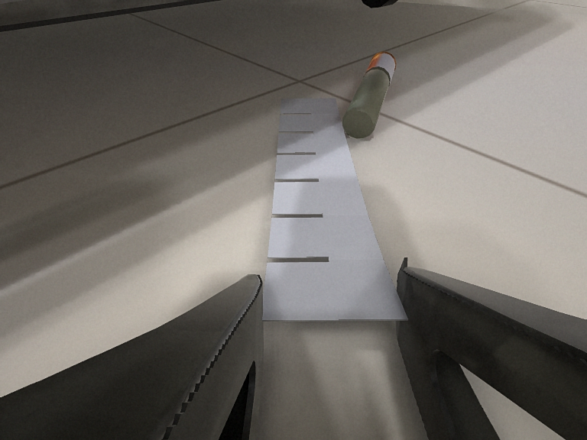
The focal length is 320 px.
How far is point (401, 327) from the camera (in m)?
0.07
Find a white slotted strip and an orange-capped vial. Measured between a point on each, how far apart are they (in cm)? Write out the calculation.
White slotted strip: at (364, 280), depth ≈ 7.3 cm
Orange-capped vial: at (358, 122), depth ≈ 13.7 cm
Difference across the image ≈ 5.7 cm
Depth difference = 13.7 - 7.3 = 6.4 cm
Distance = sqrt(difference across the image^2 + depth difference^2) = sqrt(5.7^2 + 6.4^2) = 8.6 cm
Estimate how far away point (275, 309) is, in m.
0.07
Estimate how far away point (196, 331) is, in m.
0.03
